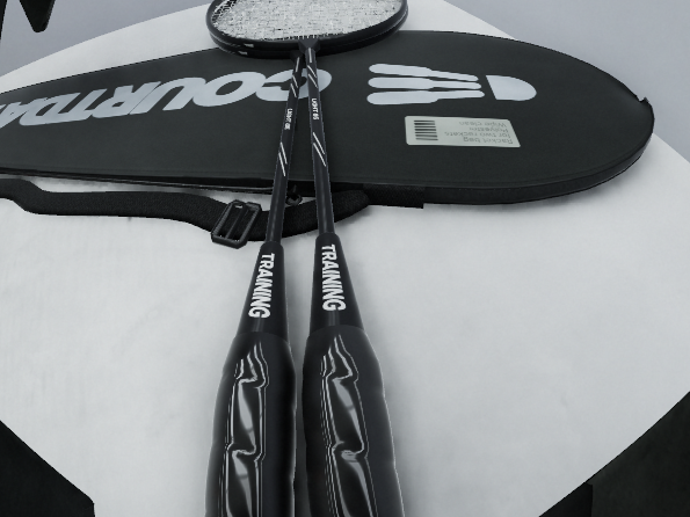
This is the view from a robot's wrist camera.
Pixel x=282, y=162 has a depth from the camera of 0.22 m.
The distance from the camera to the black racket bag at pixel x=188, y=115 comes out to 0.28 m.
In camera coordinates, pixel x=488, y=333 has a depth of 0.17 m.
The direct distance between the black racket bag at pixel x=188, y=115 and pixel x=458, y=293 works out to 0.21 m.
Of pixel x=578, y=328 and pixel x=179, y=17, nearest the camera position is pixel x=578, y=328.
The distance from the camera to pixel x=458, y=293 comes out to 0.18 m.
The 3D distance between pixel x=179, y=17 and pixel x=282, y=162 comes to 0.38 m.
